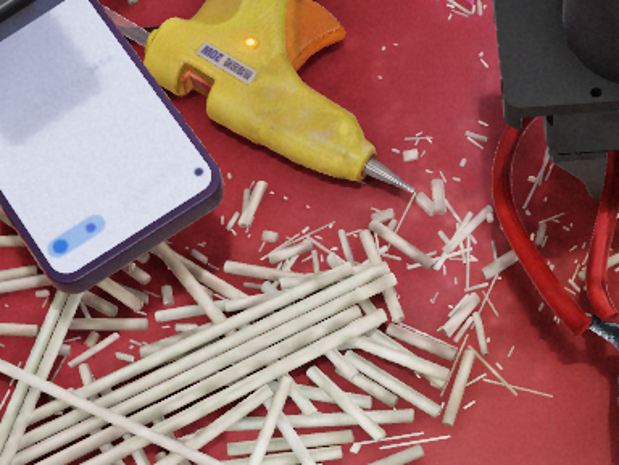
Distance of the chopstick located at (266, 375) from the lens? The camera is 74.8 cm from the chopstick located at (266, 375).
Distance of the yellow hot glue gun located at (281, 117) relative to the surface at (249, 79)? ~2.2 cm
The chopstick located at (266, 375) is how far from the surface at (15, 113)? They're about 14.2 cm apart.
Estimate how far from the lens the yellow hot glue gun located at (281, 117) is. About 78.2 cm.
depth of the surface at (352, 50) Roughly 82.1 cm from the viewpoint.
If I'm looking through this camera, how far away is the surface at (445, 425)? Looks like 74.8 cm.
